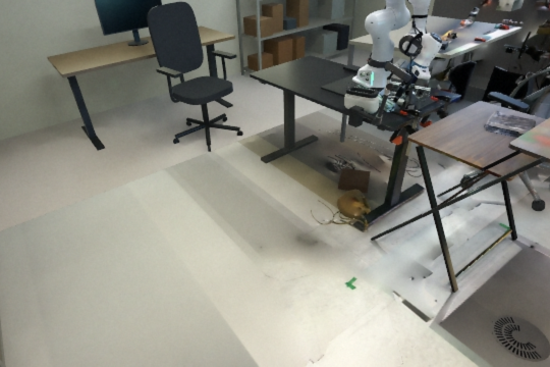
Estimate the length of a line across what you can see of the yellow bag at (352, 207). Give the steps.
Real size ≈ 21.0 cm
Endpoints: (337, 204), (370, 211)
Apparent size = √((370 - 337)² + (211 - 204)²) = 34 px
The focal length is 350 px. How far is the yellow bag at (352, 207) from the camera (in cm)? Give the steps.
Depth = focal length · real size / apparent size = 350 · 21.0 / 34 = 216.2 cm
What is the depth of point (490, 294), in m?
1.739
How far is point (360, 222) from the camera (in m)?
2.167
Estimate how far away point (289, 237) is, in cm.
215.3
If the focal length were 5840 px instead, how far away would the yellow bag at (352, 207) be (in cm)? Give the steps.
Depth = focal length · real size / apparent size = 5840 · 21.0 / 34 = 3607.1 cm
